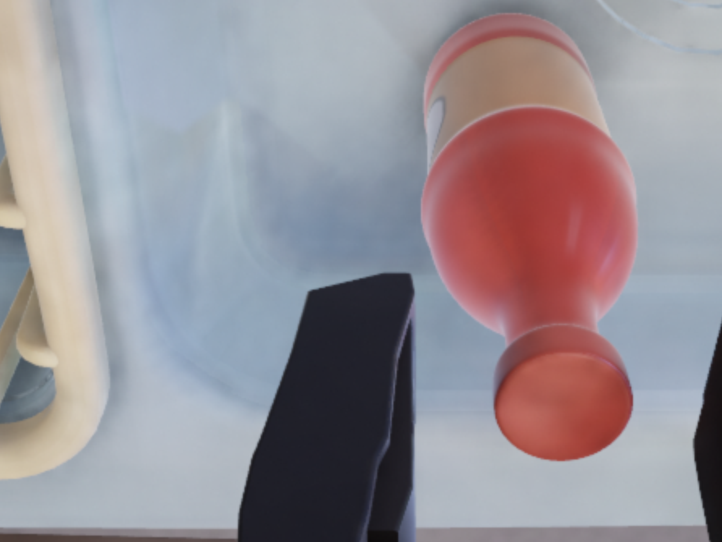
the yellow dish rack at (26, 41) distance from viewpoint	16.5 cm.
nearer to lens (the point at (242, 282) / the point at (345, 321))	The point at (345, 321).
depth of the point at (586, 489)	21.2 cm.
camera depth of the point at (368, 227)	24.9 cm.
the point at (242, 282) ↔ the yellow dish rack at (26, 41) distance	8.2 cm.
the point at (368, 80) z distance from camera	23.3 cm.
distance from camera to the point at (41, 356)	19.2 cm.
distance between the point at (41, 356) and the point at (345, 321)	8.2 cm.
